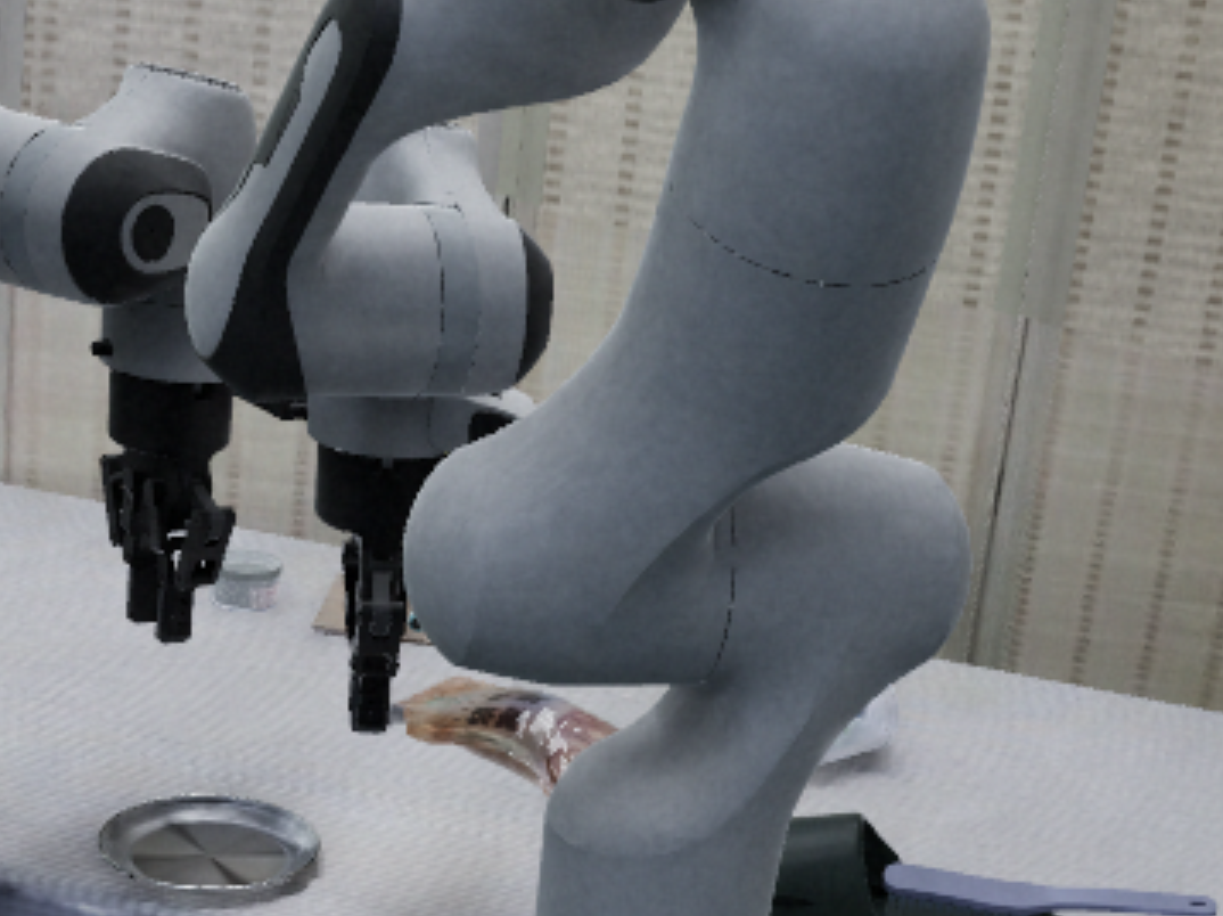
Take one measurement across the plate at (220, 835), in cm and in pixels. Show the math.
Real size: about 13.6 cm
Edges: (99, 844), (320, 844)
Size in pixels = 320 - 99 = 221 px
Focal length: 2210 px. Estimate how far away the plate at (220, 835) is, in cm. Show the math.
Depth = focal length * real size / size in pixels = 2210 * 13.6 / 221 = 136.0 cm
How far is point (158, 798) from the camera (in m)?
1.471
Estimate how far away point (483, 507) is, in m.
0.906
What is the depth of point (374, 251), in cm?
107.5
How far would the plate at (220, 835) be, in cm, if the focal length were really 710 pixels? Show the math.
Depth = focal length * real size / size in pixels = 710 * 13.6 / 221 = 43.7 cm
